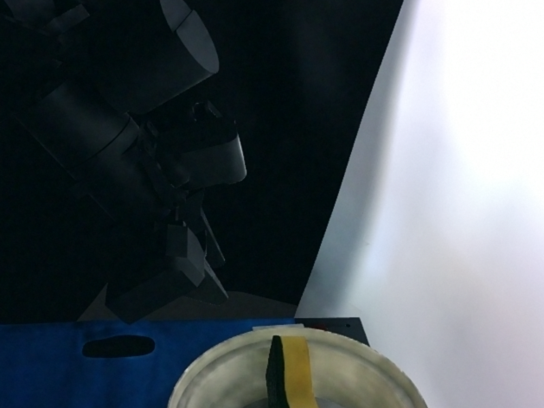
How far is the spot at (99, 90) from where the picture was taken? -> In camera coordinates, the spot at (99, 90) has a depth of 299 mm.
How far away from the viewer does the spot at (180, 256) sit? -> From the lens, the spot at (180, 256) is about 305 mm away.
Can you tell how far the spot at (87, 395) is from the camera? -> The spot at (87, 395) has a depth from the camera of 471 mm.
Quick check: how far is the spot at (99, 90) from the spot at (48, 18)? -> The spot at (99, 90) and the spot at (48, 18) sit about 67 mm from each other.
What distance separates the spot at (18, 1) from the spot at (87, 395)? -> Measured point to point, the spot at (18, 1) and the spot at (87, 395) are 345 mm apart.
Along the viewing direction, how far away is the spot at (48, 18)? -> The spot at (48, 18) appears at a camera distance of 320 mm.
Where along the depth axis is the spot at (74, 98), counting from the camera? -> The spot at (74, 98) is at a depth of 312 mm.
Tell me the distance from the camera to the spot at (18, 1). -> Measured from the camera, the spot at (18, 1) is 289 mm away.
